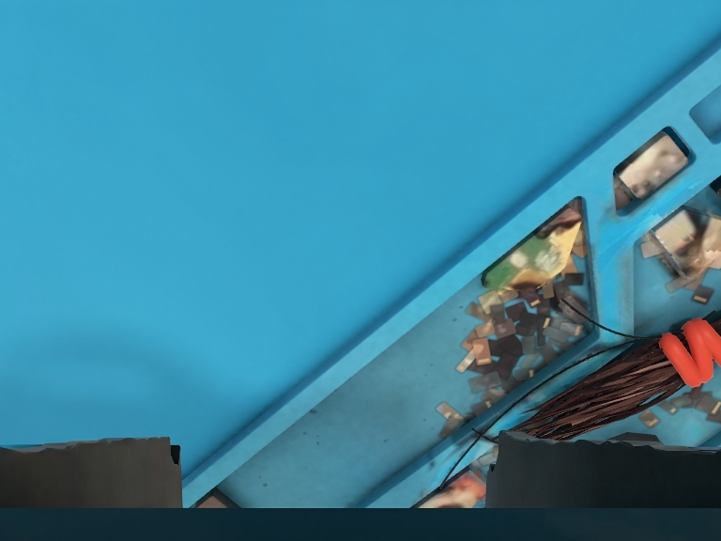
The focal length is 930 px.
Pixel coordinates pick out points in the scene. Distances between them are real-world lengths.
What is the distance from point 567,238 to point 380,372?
0.054 m

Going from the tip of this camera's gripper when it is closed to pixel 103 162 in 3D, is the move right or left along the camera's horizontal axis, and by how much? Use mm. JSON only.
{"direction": "left", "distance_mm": 53}

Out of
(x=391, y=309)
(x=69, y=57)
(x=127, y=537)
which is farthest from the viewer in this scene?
(x=391, y=309)

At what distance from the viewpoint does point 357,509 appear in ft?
0.125

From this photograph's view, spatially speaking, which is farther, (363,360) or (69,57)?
(363,360)

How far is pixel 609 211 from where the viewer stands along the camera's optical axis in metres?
0.205

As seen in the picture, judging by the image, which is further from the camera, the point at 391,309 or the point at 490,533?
the point at 391,309

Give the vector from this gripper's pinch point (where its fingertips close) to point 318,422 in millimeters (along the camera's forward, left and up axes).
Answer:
(113, 7, -9)

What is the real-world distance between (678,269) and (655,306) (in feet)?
0.034

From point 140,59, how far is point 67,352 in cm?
7.3

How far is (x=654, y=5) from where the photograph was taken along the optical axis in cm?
19.2

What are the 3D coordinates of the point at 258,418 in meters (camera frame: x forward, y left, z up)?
(0.229, 0.025, -0.036)

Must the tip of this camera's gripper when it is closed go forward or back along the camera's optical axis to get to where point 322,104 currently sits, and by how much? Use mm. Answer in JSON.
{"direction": "forward", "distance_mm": 80}

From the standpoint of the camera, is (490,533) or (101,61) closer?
(490,533)

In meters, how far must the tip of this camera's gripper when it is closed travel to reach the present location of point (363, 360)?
0.101

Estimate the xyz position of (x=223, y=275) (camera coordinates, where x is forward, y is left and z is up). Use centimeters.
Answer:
(21.3, 3.1, -0.1)

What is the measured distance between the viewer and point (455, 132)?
201mm

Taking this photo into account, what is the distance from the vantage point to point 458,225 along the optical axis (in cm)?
21.0

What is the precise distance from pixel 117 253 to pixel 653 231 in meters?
0.120

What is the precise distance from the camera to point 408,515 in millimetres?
38

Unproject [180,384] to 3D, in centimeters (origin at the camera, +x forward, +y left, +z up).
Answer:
(22.4, 4.4, -2.8)

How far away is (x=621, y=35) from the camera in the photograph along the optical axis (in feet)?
0.636

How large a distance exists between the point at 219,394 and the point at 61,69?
0.277 ft

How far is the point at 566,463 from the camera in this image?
0.082 metres

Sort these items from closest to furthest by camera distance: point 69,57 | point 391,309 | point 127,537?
1. point 127,537
2. point 69,57
3. point 391,309

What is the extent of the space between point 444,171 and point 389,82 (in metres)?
0.023

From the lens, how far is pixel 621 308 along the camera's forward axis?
215 mm
